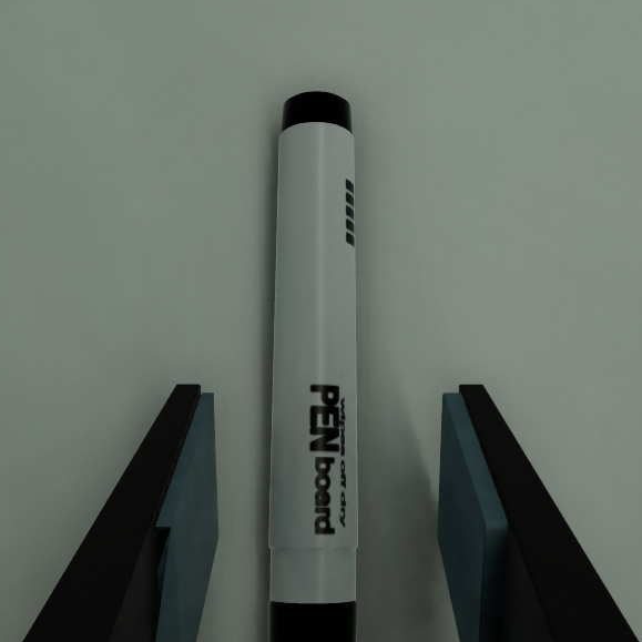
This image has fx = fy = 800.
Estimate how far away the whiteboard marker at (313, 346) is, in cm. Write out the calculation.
True size ≈ 10.0 cm
Endpoints: (313, 90), (313, 602)
Size in pixels = 602 − 90 = 512 px
Depth = focal length × true size / size in pixels = 800 × 10.0 / 512 = 15.6 cm
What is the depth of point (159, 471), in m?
0.110
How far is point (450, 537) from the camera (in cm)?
12.7
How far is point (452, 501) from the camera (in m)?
0.125
